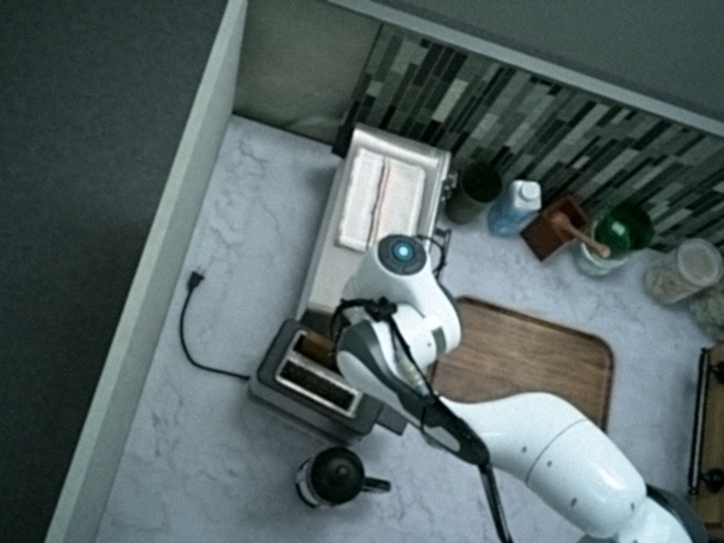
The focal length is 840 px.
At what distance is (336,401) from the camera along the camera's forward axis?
5.094 ft

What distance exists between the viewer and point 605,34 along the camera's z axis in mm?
2951

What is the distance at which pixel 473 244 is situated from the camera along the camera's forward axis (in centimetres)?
183.1

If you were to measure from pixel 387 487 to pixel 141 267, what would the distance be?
1.991 ft

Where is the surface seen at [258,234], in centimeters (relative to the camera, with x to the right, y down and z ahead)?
(-21.2, -7.7, 173.2)

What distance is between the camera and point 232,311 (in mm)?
1671

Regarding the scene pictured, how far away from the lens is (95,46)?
2.724 metres

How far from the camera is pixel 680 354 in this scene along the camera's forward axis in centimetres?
185.7

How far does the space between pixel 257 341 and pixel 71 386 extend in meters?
0.969

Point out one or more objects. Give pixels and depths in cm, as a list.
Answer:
- blue bottle (500, 215): 178.2 cm
- dark cylindrical container (459, 210): 177.1 cm
- green cup (625, 235): 179.9 cm
- brown wooden holder (537, 238): 180.9 cm

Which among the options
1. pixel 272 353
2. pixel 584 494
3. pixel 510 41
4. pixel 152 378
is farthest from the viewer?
pixel 510 41

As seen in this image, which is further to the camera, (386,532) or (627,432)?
(627,432)

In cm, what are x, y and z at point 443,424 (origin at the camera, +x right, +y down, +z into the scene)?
(9.9, 18.6, 102.5)

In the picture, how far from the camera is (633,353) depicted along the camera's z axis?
183.4 cm

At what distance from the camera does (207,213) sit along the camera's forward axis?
1.722 metres

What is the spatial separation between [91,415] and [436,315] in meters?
0.473

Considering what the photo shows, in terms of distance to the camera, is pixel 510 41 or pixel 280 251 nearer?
pixel 280 251

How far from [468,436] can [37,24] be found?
228.7cm
